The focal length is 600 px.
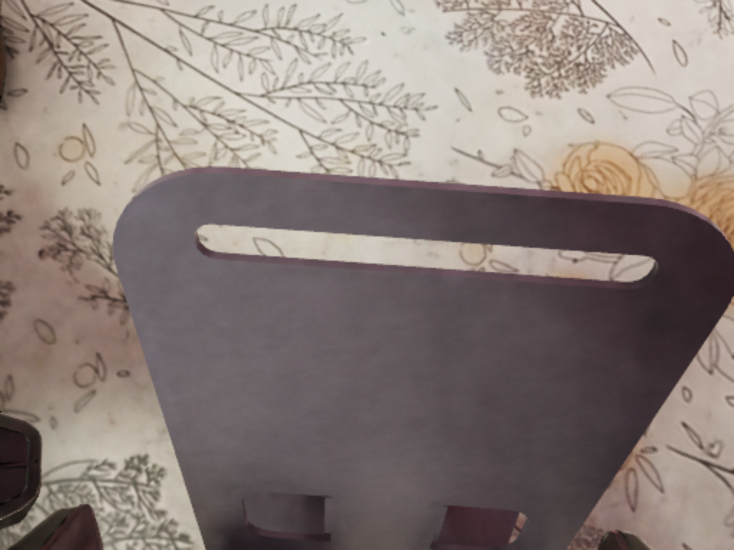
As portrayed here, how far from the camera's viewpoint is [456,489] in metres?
0.083

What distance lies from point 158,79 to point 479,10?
0.326 ft

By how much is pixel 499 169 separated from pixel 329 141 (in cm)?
5.0

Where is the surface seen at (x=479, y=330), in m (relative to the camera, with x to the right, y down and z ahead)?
(0.011, 0.006, 0.061)

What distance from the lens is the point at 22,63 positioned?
0.583 ft

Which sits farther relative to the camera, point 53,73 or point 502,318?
point 53,73

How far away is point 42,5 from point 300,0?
0.077 metres

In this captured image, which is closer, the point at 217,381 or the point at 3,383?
the point at 217,381

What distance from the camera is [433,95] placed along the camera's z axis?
0.180m

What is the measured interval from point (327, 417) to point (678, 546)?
130mm

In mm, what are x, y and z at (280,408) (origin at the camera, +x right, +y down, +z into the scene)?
(-10, 16, 72)

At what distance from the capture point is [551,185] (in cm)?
17.5

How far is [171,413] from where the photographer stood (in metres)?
0.074

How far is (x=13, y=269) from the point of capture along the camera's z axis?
16.5cm

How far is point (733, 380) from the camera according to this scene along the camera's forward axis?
165mm

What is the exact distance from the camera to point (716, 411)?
0.534 ft
